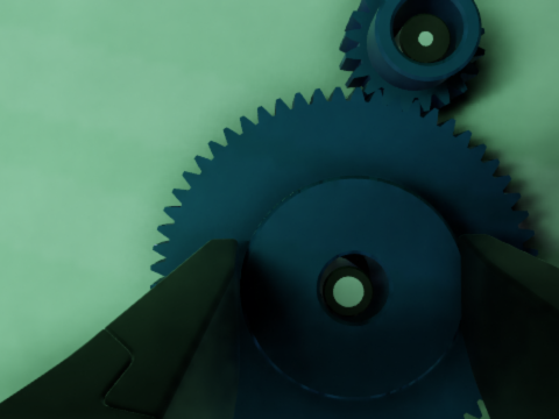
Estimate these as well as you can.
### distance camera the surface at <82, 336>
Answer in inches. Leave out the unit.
5.0

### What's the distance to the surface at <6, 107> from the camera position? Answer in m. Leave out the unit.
0.125

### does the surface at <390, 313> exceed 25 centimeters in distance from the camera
no

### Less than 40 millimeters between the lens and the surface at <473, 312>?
no

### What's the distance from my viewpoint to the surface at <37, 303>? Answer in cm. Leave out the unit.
12.6

